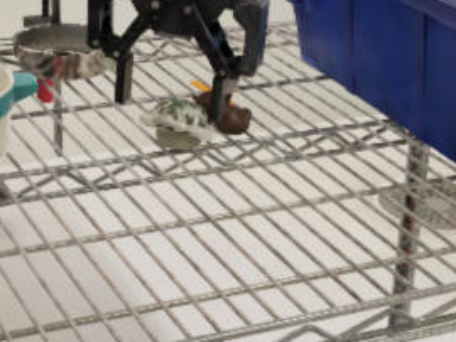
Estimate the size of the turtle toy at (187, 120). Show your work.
Real size ≈ 4.5 cm
Edge pixels: (157, 137), (205, 111)
Size in pixels = √((205 − 157)² + (137 − 111)²) = 55 px
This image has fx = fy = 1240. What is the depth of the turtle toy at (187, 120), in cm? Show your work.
Depth = focal length × real size / size in pixels = 1240 × 4.5 / 55 = 101.5 cm
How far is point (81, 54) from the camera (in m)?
1.12
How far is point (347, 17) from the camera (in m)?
1.09
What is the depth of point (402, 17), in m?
1.00
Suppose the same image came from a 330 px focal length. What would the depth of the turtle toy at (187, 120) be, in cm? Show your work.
Depth = focal length × real size / size in pixels = 330 × 4.5 / 55 = 27.0 cm
